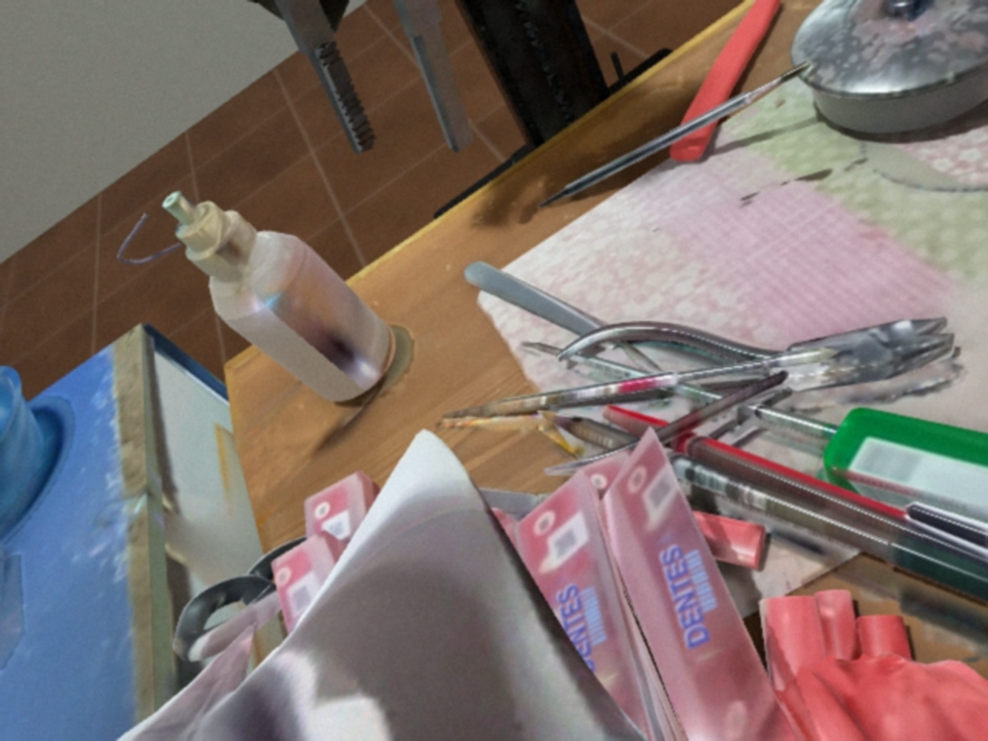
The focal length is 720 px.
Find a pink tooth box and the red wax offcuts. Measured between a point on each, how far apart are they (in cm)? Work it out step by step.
Pink tooth box: at (676, 599), depth: about 19.6 cm
Red wax offcuts: at (795, 618), depth: about 21.0 cm
Difference across the image: about 3.9 cm
Depth difference = 21.0 - 19.6 = 1.4 cm
Distance = sqrt(difference across the image^2 + depth difference^2) = sqrt(3.9^2 + 1.4^2) = 4.1 cm
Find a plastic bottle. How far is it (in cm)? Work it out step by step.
Pixel: (274, 303)
Edge pixels: (267, 354), (342, 280)
Span in the image = sqrt((342 - 267)^2 + (354 - 280)^2) = 105 px
True span: about 4.8 cm
Distance = focal length * true span / span in the image = 720 * 4.8 / 105 = 32.9 cm
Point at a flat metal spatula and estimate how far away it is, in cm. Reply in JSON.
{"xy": [575, 318], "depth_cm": 32.5}
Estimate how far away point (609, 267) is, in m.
0.337
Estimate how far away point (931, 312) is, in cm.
25.5
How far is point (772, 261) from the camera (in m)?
0.298
